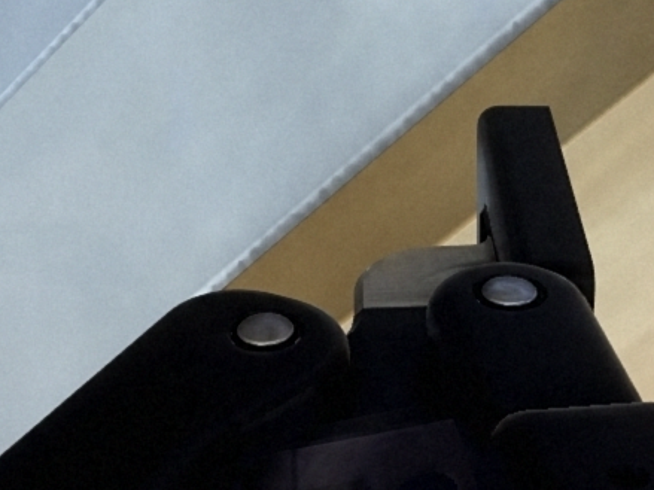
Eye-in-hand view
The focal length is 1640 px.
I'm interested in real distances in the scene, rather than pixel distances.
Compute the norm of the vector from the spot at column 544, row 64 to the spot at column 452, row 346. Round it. 0.23m.
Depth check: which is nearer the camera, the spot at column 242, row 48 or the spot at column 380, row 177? The spot at column 380, row 177.
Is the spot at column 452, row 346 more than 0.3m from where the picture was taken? No.
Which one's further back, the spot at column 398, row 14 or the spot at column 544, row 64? The spot at column 398, row 14.
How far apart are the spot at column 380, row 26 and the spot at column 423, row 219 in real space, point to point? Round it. 0.07m.
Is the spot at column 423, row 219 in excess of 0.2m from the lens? Yes.
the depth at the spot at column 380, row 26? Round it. 0.40m.
